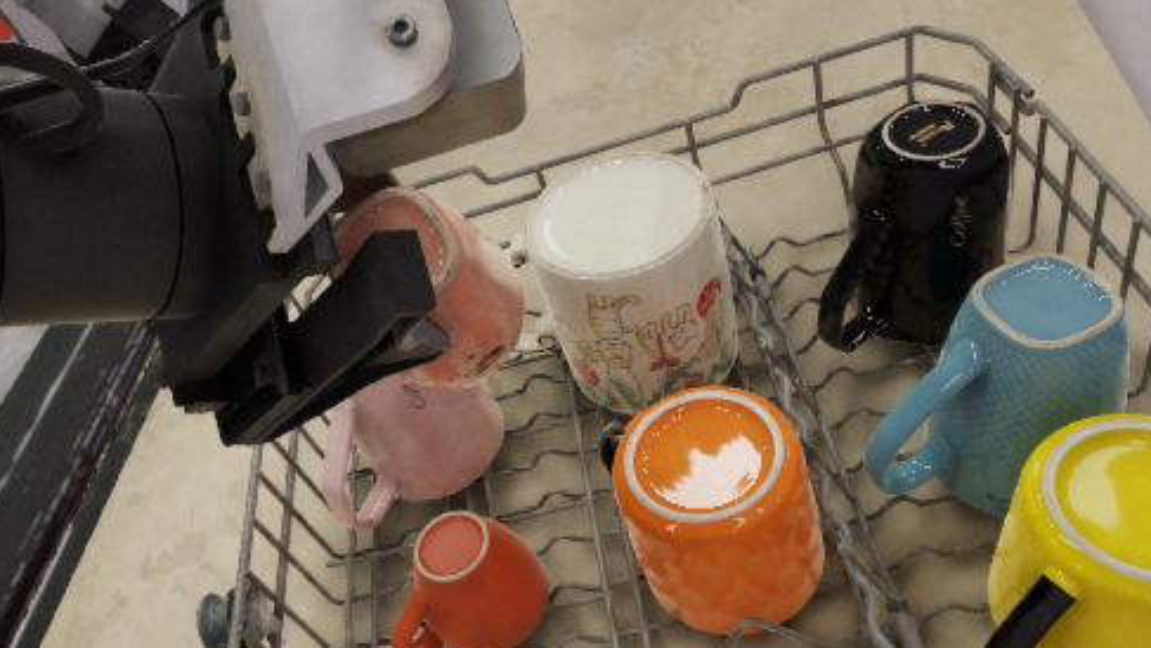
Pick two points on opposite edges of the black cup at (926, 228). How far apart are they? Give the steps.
Physical span: about 12.9 cm
Edge pixels: (897, 342), (959, 102)
Span in pixels = sqrt((959 - 897)^2 + (342 - 102)^2) = 248 px
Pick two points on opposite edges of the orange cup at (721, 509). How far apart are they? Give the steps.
Physical span: about 8.3 cm
Edge pixels: (631, 543), (807, 479)
Span in pixels = sqrt((807 - 631)^2 + (543 - 479)^2) = 187 px
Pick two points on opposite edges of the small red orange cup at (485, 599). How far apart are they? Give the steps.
Physical span: about 6.7 cm
Edge pixels: (413, 582), (542, 614)
Span in pixels = sqrt((542 - 413)^2 + (614 - 582)^2) = 133 px
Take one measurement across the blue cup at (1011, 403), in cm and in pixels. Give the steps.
Physical span: about 11.9 cm
Edge pixels: (952, 492), (1098, 274)
Span in pixels = sqrt((1098 - 952)^2 + (492 - 274)^2) = 262 px
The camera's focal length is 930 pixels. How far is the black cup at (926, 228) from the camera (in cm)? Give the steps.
Distance = focal length * physical span / span in pixels = 930 * 12.9 / 248 = 48.4 cm
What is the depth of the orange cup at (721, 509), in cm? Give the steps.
Distance = focal length * physical span / span in pixels = 930 * 8.3 / 187 = 41.3 cm
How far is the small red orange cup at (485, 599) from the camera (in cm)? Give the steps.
Distance = focal length * physical span / span in pixels = 930 * 6.7 / 133 = 46.8 cm
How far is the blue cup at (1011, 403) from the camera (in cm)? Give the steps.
Distance = focal length * physical span / span in pixels = 930 * 11.9 / 262 = 42.2 cm
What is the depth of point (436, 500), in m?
0.552
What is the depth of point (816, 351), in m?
0.543
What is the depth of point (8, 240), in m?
0.192
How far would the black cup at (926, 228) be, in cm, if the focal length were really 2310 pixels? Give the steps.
Distance = focal length * physical span / span in pixels = 2310 * 12.9 / 248 = 120.2 cm
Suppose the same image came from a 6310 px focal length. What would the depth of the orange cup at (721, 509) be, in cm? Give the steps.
Distance = focal length * physical span / span in pixels = 6310 * 8.3 / 187 = 280.1 cm
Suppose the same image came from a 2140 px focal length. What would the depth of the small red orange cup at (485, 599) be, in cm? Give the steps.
Distance = focal length * physical span / span in pixels = 2140 * 6.7 / 133 = 107.8 cm
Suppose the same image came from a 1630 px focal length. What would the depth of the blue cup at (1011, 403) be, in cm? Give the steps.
Distance = focal length * physical span / span in pixels = 1630 * 11.9 / 262 = 74.0 cm
